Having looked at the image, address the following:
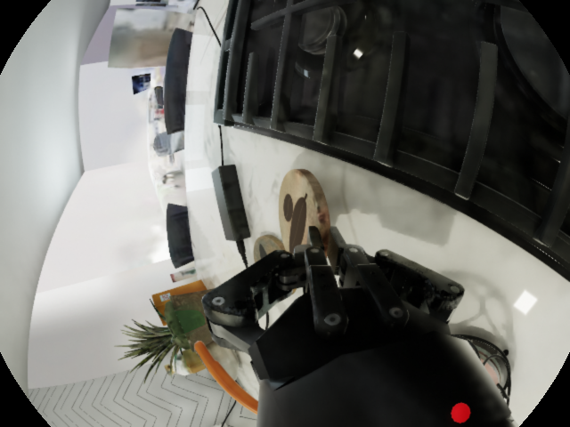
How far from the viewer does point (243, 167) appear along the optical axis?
336 mm

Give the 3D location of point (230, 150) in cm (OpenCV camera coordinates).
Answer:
(-9.6, -11.0, 36.3)

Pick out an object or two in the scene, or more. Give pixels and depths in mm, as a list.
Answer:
- coaster holder (464,336): 109 mm
- black stovetop (399,60): 97 mm
- black power adapter (224,201): 342 mm
- green plant (188,321): 508 mm

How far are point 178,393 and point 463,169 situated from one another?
1267 millimetres

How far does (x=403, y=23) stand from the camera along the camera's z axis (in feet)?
0.389

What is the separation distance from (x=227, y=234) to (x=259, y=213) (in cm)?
8.0

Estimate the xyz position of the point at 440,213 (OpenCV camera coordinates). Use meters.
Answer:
(0.111, 0.000, 0.129)

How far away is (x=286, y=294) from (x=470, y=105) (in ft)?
0.610

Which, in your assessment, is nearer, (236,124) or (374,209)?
(374,209)

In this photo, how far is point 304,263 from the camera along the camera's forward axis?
12.2 centimetres

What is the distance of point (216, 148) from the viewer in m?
0.409

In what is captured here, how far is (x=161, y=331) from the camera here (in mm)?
516

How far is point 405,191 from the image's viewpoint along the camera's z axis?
149mm

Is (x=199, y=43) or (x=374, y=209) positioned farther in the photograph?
(x=199, y=43)

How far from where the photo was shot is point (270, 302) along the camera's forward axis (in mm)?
114

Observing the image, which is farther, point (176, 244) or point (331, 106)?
point (176, 244)

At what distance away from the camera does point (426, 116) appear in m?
0.137

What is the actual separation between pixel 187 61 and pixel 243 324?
0.818 metres
